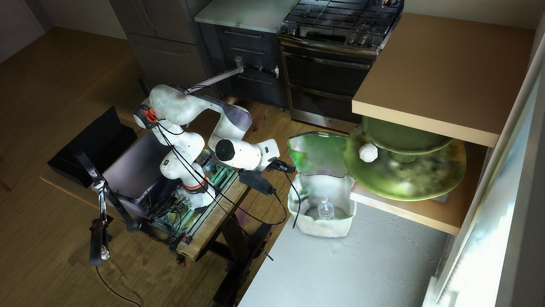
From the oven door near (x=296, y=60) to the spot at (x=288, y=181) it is 0.92 meters.
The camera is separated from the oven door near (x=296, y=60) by 2.83 meters.
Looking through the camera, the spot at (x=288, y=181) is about 2.99 meters away.
